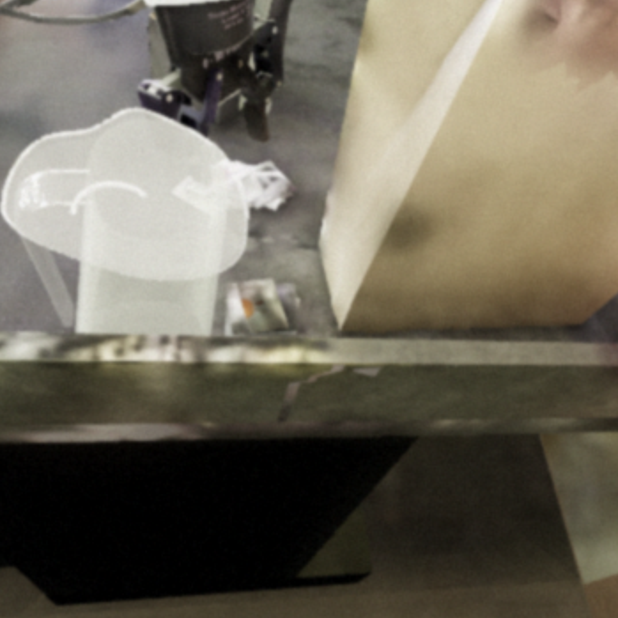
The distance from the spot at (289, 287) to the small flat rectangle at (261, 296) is 32 millimetres.
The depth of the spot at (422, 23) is 435 millimetres.
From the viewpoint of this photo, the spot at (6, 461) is 516 millimetres away.
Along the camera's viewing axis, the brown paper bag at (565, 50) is 363 millimetres out.
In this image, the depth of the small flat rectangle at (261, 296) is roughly 513 millimetres.
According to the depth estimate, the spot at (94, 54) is 701 millimetres from the camera.
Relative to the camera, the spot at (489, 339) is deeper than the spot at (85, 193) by 226 millimetres.
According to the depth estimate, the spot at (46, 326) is 504 millimetres from the camera.
